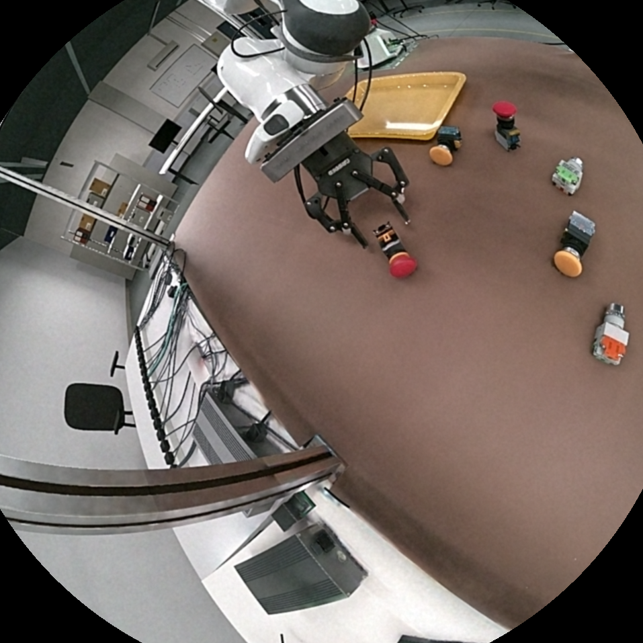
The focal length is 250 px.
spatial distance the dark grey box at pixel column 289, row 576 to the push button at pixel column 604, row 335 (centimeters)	51.6
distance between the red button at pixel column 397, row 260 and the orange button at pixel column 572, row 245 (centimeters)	23.3
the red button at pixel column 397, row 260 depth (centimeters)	31.6
